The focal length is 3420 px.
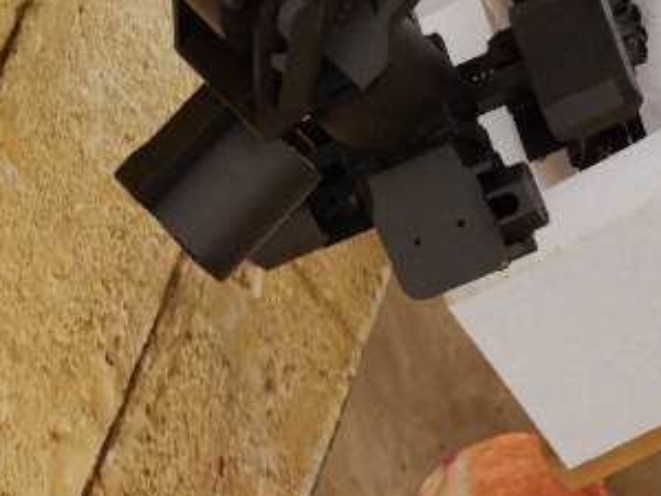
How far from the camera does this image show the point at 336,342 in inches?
86.72

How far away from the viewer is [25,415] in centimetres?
193.4

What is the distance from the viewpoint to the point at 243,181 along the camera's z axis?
1.365m

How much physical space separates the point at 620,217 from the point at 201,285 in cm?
57.3

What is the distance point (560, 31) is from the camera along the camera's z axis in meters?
1.452

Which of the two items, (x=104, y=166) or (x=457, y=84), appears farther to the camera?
(x=104, y=166)

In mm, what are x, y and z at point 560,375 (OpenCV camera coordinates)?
(108, 60, 1614)

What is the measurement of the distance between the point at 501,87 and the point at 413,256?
0.088 metres

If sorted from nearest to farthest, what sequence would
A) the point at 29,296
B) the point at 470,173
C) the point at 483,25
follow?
the point at 470,173
the point at 483,25
the point at 29,296

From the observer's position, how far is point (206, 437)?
208.6 cm

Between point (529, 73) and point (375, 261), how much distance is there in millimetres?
794

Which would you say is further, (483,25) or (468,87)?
(483,25)

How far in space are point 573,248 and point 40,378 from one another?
0.489 m

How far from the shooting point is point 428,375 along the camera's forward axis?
88.00 inches

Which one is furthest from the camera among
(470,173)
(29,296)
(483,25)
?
(29,296)

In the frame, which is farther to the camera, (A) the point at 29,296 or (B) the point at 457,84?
(A) the point at 29,296

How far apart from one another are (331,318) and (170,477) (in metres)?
0.195

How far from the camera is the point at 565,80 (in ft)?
4.744

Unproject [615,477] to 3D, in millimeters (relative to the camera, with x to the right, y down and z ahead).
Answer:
(177, 142, 2125)

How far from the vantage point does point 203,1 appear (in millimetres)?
1322

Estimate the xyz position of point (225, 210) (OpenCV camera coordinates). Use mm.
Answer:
(-42, -15, 1366)

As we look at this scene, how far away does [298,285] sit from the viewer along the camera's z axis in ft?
7.103

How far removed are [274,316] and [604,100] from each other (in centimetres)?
72.4
